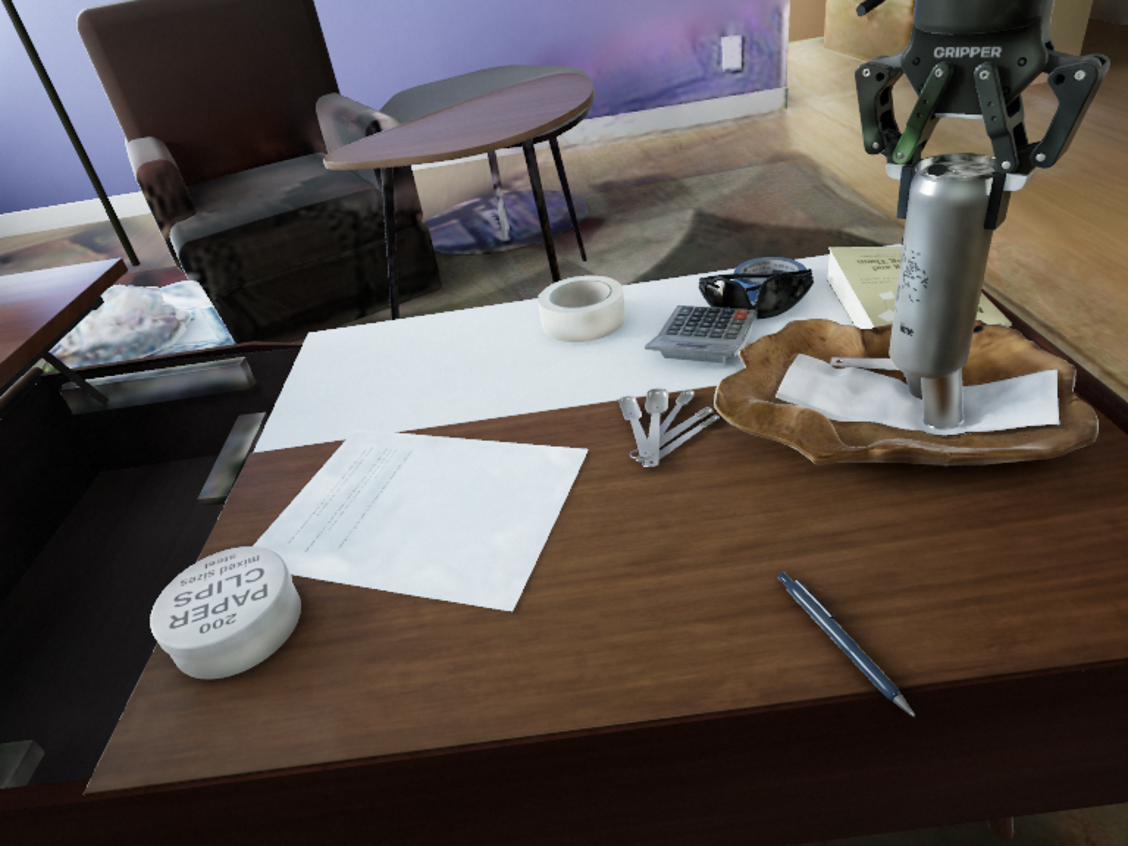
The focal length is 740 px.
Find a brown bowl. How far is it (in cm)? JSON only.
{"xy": [777, 416], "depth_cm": 66.6}
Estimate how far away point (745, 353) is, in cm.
76.5
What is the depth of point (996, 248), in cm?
192.0
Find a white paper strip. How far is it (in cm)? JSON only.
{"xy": [814, 376], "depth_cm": 74.7}
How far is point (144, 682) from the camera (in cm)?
58.3
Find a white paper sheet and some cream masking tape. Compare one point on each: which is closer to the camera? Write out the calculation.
White paper sheet: pixel (385, 491), depth ~ 74.1 cm
Cream masking tape: pixel (569, 315), depth ~ 92.0 cm
Comparison: 74.1 < 92.0
Closer: white paper sheet
